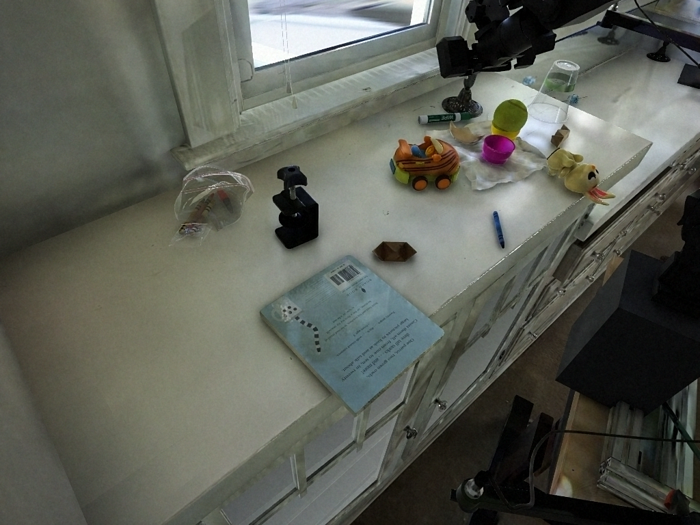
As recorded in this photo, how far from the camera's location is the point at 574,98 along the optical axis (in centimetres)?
147.9

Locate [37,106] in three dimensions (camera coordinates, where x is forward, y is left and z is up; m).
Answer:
(0.531, 0.388, 0.193)

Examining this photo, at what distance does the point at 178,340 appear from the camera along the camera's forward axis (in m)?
0.530

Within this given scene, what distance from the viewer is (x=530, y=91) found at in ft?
3.459

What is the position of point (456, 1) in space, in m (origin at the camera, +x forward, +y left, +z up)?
(0.959, -0.239, 0.588)

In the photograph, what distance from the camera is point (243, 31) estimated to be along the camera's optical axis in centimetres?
69.2

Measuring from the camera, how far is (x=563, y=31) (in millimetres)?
1301

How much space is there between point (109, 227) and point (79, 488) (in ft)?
1.246

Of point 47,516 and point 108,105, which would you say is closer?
point 47,516

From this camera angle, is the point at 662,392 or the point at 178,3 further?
the point at 662,392

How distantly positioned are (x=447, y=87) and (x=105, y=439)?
0.990m

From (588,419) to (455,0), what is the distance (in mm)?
904

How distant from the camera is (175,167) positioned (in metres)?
0.707

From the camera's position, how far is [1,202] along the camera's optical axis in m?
0.564

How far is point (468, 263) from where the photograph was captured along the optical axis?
0.646 meters

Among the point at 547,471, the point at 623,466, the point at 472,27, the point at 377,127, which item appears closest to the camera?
the point at 623,466

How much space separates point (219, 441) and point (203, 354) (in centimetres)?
11.1
